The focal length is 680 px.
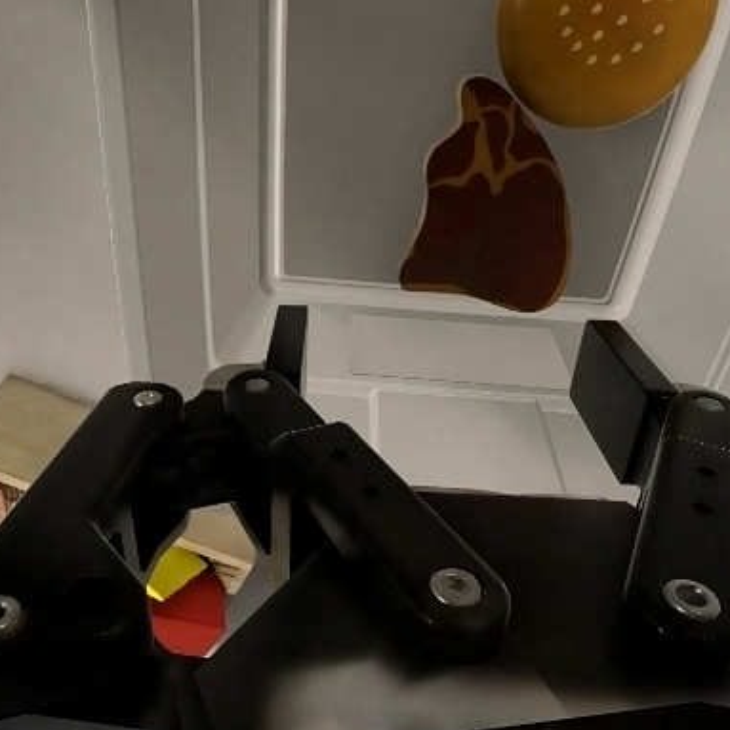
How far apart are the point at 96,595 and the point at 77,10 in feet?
0.758

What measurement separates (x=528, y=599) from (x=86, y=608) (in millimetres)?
52

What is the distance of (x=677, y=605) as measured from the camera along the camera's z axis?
7.3cm

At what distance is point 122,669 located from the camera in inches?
2.82

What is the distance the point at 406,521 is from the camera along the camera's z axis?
0.082 metres

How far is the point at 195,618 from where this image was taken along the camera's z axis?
272mm

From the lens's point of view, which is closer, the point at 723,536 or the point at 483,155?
the point at 723,536

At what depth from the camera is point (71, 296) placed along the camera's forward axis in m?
0.287

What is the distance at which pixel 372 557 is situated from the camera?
78 millimetres

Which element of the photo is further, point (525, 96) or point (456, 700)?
point (525, 96)

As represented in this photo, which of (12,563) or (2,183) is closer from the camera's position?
(12,563)

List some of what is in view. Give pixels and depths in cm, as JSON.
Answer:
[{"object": "brown toy steak", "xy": [511, 231], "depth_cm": 26.2}, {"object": "toy burger bun", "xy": [624, 31], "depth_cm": 22.6}]

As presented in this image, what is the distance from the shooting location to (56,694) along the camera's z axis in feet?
0.228

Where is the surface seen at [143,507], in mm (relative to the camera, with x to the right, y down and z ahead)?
(-39, 25, 116)

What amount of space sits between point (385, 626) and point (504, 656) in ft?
0.042

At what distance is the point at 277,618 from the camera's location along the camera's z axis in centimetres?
7.6

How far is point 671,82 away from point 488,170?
2.55 inches

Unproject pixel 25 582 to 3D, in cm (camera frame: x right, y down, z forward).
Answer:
(-3.9, 2.5, 7.4)
